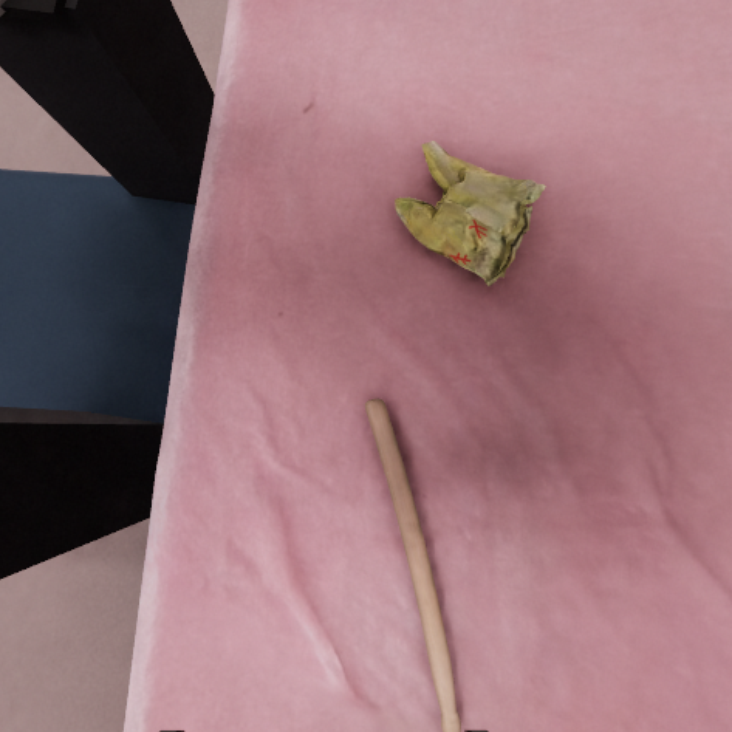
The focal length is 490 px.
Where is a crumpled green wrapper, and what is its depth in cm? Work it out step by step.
Position in the image: (483, 208)
Edge pixels: (443, 255), (483, 168)
Apparent size = sqrt((483 - 443)**2 + (255 - 168)**2) = 96 px
True size ~ 7.5 cm
Distance from the camera = focal length * true size / apparent size = 490 * 7.5 / 96 = 38.3 cm
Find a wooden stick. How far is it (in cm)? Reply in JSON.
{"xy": [378, 412], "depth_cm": 36.0}
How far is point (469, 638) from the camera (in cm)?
35.5
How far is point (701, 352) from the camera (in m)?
0.378
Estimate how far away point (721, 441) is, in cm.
37.0
